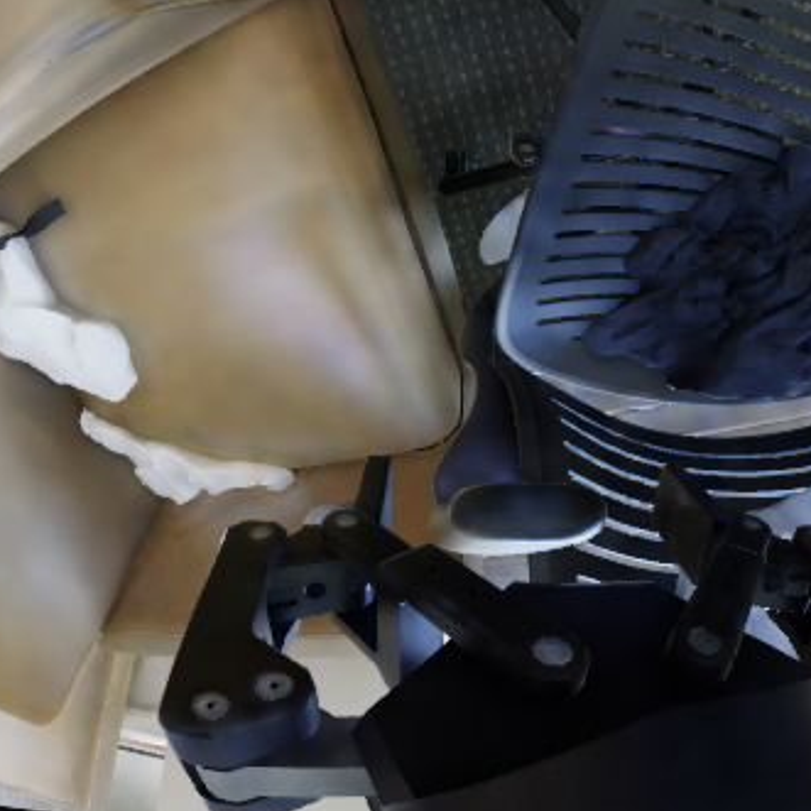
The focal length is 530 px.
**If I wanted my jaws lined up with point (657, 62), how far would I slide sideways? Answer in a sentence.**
The lateral move that lines the hand up with point (657, 62) is 14.2 cm right.

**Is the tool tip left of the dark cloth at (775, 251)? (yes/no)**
yes

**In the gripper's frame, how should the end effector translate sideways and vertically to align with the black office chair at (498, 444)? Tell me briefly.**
The gripper should go 1.7 cm right and 6.8 cm down.

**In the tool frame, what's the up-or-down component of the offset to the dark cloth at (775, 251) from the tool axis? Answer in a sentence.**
Aligning the fingers with the dark cloth at (775, 251), as seen in the wrist camera, takes a vertical move of 8.7 cm up.

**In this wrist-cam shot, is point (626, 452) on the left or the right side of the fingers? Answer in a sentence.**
With respect to the fingers, point (626, 452) is located on the right.

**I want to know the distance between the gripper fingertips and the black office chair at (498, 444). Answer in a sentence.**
The gap from the gripper tips to the black office chair at (498, 444) is around 19.9 cm.

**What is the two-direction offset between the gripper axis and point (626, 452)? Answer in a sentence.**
It's 13.9 cm right and 10.1 cm down in the gripper's frame.

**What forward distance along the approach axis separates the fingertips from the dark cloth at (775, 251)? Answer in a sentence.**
Moving straight along its axis, the tool tip reaches the level of the dark cloth at (775, 251) after 27.3 cm.

